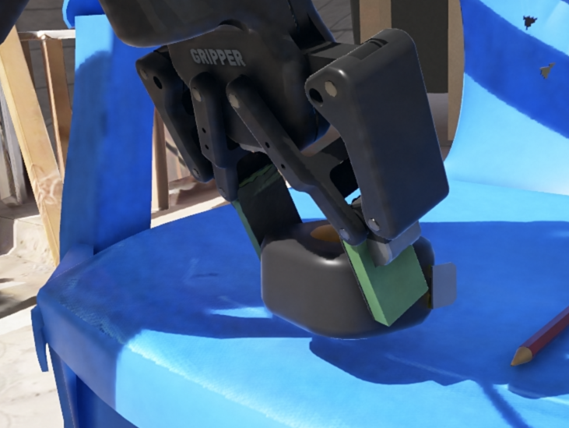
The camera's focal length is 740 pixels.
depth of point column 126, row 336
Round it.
Approx. 36 centimetres

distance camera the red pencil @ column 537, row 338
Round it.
Approx. 31 centimetres

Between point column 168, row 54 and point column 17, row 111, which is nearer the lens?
Point column 168, row 54

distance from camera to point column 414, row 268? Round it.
Approx. 27 centimetres

